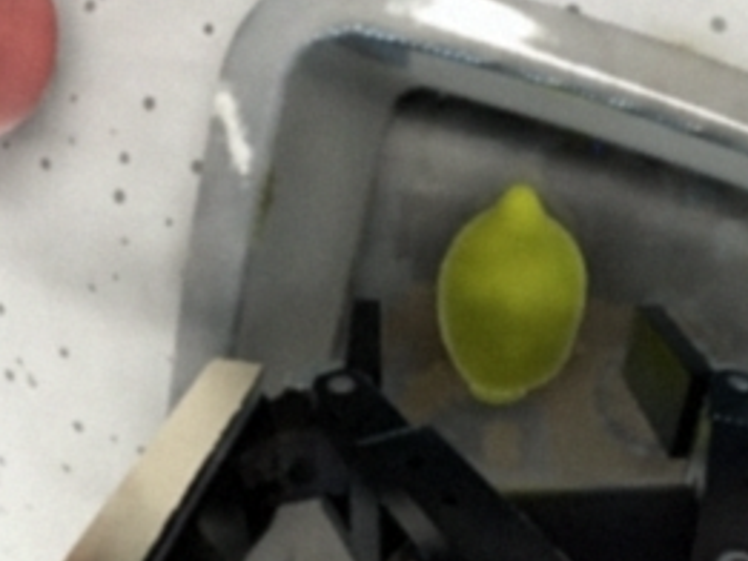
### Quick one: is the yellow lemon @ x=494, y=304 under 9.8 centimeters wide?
yes

